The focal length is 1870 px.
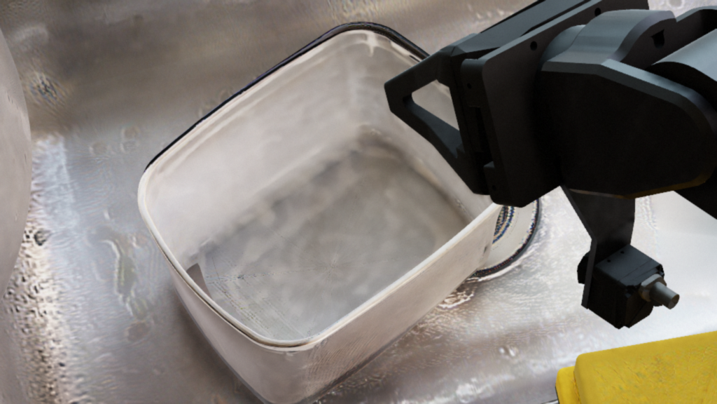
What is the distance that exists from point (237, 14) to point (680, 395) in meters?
0.40

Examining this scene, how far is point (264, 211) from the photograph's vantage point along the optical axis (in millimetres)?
1083

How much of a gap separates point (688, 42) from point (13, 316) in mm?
439

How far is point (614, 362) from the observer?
86.0 cm

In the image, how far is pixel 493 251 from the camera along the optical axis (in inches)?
42.37

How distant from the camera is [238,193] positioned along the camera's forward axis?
1.05 metres

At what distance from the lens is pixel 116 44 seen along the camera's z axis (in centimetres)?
111.2

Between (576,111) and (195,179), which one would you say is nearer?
(576,111)

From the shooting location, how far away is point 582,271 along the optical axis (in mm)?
821

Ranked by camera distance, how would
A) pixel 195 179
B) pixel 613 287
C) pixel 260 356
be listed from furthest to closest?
pixel 195 179
pixel 260 356
pixel 613 287

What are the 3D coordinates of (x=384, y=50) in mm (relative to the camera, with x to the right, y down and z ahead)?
(14, -81, 1001)

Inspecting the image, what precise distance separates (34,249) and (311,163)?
16.5 cm

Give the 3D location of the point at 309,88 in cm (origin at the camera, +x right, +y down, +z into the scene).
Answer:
(-2.6, -6.1, 101.4)

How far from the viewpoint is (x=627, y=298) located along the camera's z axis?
80.0cm

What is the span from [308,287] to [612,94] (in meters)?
0.38

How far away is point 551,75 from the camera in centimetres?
73.9

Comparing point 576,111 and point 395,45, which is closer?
point 576,111
